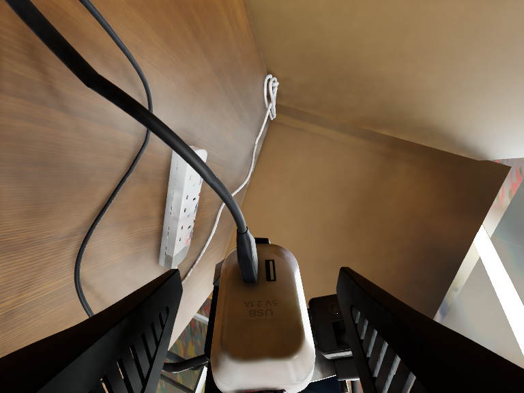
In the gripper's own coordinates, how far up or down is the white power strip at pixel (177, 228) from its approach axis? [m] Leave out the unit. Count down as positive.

+0.089

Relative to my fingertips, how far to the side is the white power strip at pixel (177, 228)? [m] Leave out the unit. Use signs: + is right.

-0.128

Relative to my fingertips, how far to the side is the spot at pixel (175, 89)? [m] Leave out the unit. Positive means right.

-0.099

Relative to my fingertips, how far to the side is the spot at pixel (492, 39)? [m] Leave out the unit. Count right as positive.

+0.285

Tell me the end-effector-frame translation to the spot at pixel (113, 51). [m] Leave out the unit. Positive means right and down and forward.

[-0.114, -0.115, +0.114]

